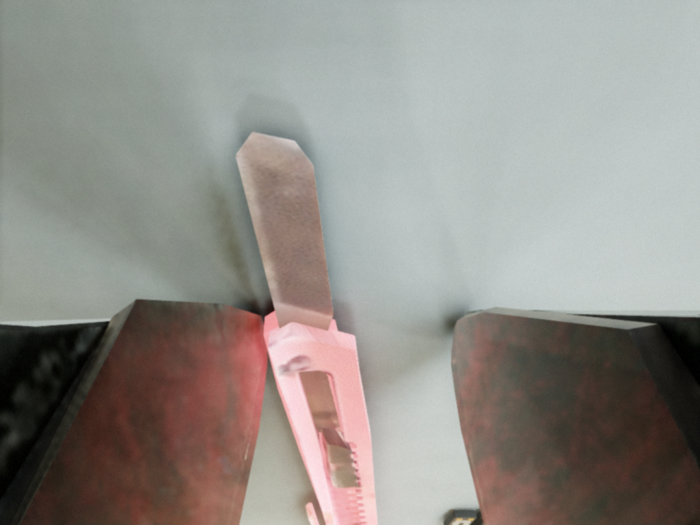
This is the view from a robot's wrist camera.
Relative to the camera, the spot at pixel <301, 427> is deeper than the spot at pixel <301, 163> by 4.5 centimetres.
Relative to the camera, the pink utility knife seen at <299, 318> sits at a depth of 8.6 centimetres.
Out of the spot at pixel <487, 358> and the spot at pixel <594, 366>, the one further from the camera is the spot at pixel <487, 358>.
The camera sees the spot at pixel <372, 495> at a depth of 13.9 centimetres.
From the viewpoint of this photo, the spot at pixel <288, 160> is 6.3 centimetres away.
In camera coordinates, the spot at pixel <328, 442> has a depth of 11.3 centimetres.
